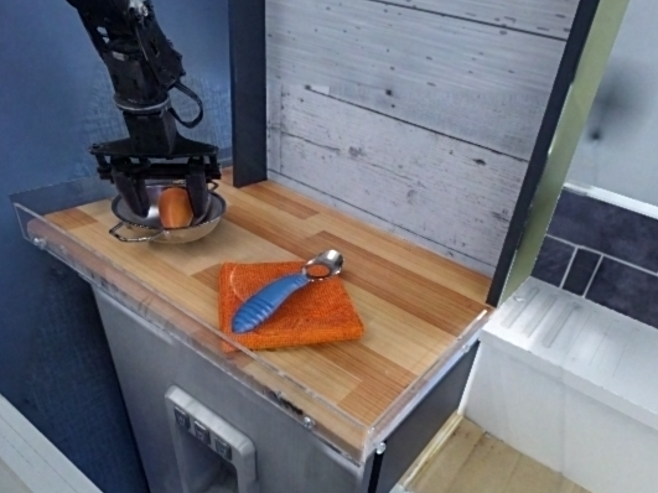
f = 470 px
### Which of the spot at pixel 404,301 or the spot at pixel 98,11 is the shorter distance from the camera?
spot at pixel 98,11

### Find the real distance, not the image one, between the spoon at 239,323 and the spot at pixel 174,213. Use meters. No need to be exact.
0.17

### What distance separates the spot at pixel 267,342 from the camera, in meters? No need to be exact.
0.34

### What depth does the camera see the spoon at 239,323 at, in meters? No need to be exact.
0.34

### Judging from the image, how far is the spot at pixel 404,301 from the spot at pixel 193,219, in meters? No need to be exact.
0.23

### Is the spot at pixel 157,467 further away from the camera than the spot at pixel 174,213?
Yes.

